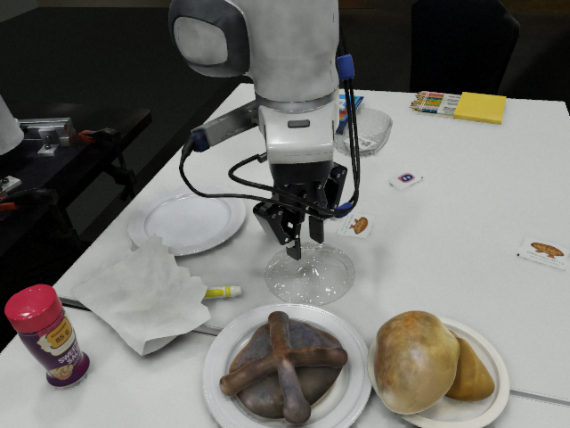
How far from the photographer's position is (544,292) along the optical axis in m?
0.609

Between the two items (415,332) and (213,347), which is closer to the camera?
(415,332)

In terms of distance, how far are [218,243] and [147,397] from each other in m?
0.248

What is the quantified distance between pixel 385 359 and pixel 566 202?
46.4cm

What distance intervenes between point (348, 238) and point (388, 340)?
0.806ft

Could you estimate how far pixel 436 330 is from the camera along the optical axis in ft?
1.596

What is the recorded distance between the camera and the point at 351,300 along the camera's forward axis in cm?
62.0

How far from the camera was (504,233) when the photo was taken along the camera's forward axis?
70.4 centimetres

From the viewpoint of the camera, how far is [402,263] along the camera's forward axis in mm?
668

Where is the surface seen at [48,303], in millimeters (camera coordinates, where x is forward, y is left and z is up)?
(483, 240, -91)

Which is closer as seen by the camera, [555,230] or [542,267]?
[542,267]

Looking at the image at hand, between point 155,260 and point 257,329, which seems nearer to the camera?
point 257,329

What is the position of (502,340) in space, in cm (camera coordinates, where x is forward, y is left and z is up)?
(55.6, -25.4, -14.7)

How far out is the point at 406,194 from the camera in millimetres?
797

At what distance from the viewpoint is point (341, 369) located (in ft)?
1.726

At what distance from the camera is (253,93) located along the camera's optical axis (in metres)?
1.179

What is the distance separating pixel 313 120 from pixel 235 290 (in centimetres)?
27.2
